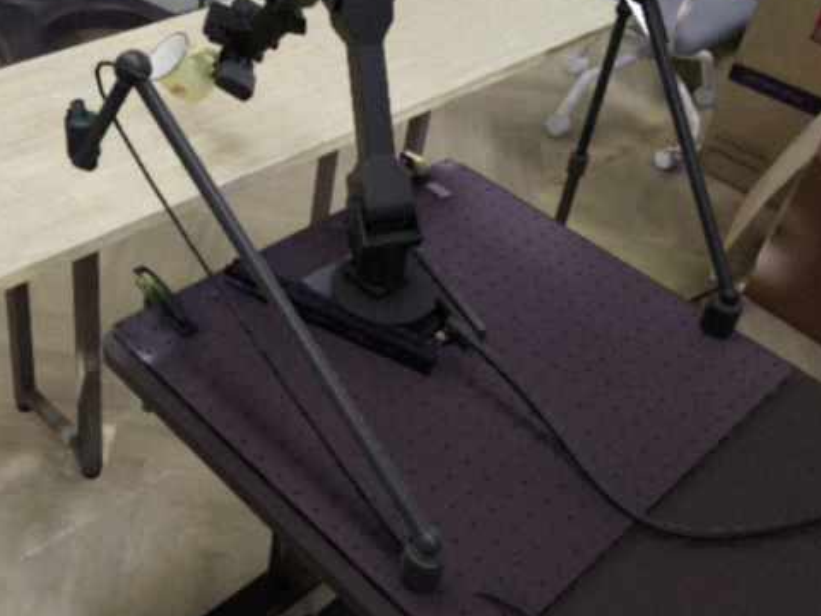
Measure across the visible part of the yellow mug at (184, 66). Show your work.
True span ≈ 9.3 cm
Edge pixels: (168, 92), (198, 46)
Span in pixels = √((198 - 168)² + (92 - 46)²) = 55 px
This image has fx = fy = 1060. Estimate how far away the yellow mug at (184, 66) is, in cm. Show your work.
Depth = focal length · true span / span in pixels = 1060 · 9.3 / 55 = 179.2 cm
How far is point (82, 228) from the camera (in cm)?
160.4
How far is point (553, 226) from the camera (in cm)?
159.0
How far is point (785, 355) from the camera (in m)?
2.554
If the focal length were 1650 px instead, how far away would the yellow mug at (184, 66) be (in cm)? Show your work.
Depth = focal length · true span / span in pixels = 1650 · 9.3 / 55 = 279.0 cm
